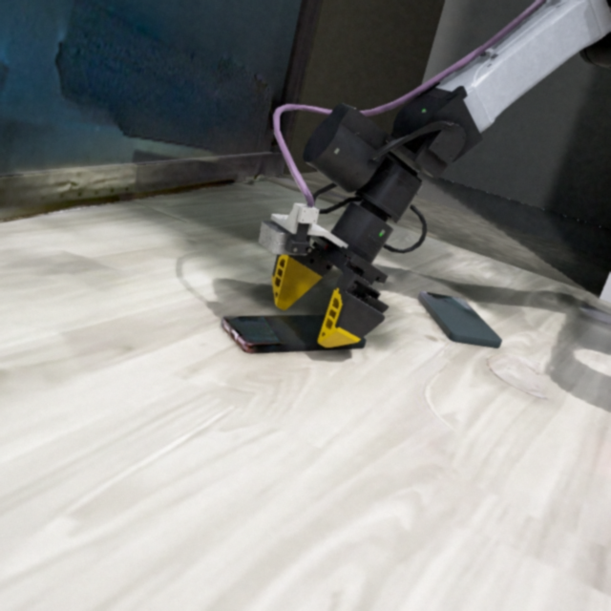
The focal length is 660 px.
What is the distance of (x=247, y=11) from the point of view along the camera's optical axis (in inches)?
49.27

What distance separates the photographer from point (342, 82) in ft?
5.79

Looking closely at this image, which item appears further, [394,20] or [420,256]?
[394,20]

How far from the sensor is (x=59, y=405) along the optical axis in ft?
1.67

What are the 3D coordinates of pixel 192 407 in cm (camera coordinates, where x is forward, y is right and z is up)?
(55.0, -9.5, -8.5)

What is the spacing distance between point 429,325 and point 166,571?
567mm

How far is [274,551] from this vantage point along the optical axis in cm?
41.6

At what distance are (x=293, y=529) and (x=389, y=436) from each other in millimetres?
167

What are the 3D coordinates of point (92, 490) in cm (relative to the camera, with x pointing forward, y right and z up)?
(42.9, -13.9, -12.0)

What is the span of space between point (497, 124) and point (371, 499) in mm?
1970

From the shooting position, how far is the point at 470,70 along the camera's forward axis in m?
0.69

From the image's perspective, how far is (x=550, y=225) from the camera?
6.257ft

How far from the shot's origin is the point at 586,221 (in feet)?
7.04

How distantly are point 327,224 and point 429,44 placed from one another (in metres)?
1.25

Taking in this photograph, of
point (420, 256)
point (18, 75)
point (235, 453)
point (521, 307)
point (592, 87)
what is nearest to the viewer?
point (235, 453)

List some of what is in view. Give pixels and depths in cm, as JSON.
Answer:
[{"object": "phone", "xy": [451, 313], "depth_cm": 90.2}]

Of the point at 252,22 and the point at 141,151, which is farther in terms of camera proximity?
the point at 252,22

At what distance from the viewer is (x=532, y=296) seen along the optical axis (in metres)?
1.13
